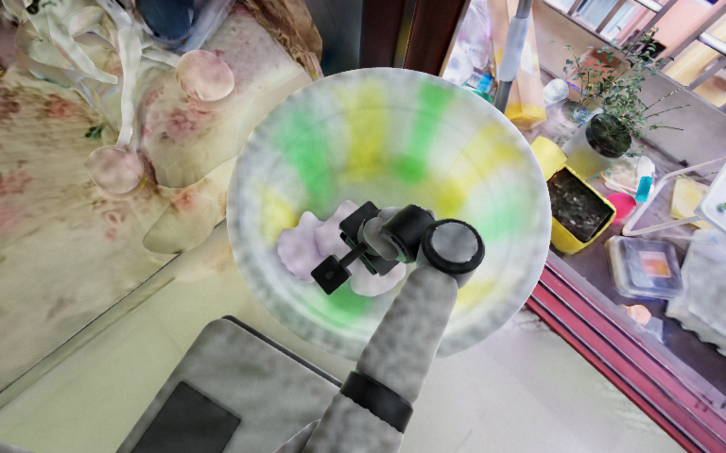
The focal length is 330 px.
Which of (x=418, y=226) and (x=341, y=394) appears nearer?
(x=341, y=394)

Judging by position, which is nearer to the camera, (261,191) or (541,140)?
(261,191)

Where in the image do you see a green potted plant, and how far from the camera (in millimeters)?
(588,141), 1066 millimeters

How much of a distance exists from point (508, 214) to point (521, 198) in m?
0.04

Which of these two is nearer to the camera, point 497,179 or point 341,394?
point 341,394

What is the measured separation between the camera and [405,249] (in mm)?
374

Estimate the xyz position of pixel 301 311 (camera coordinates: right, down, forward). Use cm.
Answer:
(-8.2, 11.4, 44.1)

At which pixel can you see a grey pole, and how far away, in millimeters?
(508, 65), 525 millimeters

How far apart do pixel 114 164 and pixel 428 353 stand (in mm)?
559

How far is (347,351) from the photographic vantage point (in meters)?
0.41

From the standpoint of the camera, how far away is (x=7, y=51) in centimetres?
69.0

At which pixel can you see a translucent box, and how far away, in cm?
(662, 266), 104.3 cm

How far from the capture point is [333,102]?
585mm

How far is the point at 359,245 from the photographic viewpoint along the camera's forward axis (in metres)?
0.46

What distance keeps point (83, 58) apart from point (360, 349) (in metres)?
0.60

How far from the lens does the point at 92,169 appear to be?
0.53m

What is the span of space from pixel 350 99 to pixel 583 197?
0.90 meters

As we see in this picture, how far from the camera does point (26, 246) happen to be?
0.54 metres

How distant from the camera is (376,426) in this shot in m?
0.25

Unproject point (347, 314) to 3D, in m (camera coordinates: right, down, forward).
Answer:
(-0.026, 0.150, 0.563)
